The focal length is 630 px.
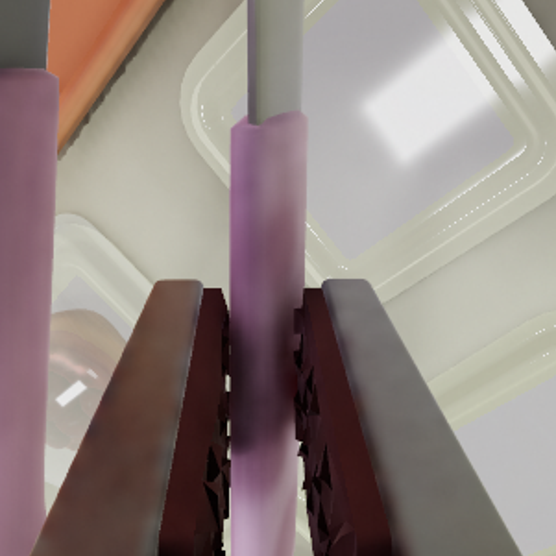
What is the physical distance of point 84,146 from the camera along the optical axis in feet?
0.539

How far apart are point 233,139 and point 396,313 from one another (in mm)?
105

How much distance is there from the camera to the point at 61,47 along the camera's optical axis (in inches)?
5.93

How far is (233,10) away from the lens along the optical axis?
5.52 inches

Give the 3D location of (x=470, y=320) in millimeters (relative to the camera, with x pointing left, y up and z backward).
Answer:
(-45, -10, -150)

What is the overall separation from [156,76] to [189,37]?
0.012 meters

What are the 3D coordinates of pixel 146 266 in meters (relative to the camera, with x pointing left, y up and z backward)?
(0.036, 0.003, -0.173)

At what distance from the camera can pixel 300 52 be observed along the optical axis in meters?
0.067

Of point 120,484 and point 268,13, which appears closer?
point 120,484

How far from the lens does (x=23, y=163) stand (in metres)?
0.074

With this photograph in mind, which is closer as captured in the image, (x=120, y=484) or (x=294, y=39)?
(x=120, y=484)

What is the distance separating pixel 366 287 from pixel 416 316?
8.9 centimetres

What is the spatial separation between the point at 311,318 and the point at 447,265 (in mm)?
92

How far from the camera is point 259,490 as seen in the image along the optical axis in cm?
6.9

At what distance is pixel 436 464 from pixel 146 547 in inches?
0.73

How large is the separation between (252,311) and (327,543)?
2.4 centimetres

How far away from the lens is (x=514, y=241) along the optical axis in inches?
5.50

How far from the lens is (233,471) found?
2.69 inches

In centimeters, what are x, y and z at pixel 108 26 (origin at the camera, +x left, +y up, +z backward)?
(3.7, 5.4, -14.5)

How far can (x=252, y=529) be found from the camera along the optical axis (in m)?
0.070
